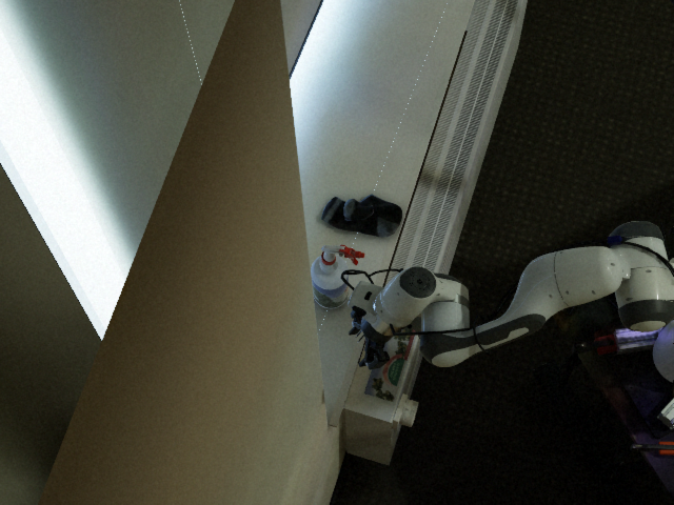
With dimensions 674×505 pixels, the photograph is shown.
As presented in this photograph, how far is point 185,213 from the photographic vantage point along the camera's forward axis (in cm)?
141.6

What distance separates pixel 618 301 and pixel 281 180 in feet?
3.64

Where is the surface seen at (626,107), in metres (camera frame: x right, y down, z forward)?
(0.895, -0.448, 4.460)

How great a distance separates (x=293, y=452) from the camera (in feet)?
9.24

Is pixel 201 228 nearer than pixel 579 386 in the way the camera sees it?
Yes

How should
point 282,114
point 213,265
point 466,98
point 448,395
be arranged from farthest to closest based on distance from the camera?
point 448,395, point 466,98, point 282,114, point 213,265

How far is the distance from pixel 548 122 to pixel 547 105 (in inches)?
2.29

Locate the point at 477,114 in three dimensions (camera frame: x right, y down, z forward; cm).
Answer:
(37.2, -36.6, 381.0)

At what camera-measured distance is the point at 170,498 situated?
1741 millimetres

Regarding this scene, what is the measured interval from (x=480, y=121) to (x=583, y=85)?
0.81 meters

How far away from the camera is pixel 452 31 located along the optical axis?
3.70 meters

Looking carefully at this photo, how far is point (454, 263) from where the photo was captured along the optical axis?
428.6 centimetres

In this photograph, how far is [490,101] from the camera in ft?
12.54

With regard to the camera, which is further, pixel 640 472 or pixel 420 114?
pixel 640 472

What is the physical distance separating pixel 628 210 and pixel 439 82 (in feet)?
3.20

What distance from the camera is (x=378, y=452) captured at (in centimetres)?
382.6

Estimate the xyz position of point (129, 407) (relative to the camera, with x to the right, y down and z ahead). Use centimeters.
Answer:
(-20.4, 15.2, 141.2)

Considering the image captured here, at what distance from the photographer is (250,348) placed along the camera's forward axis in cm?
199.8

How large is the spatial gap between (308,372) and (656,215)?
195.5 centimetres

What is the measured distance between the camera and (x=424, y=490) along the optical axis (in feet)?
13.26

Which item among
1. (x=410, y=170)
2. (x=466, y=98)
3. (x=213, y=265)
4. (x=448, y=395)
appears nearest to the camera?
(x=213, y=265)

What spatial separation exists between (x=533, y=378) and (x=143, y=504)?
266.8 cm

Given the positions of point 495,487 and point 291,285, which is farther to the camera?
point 495,487
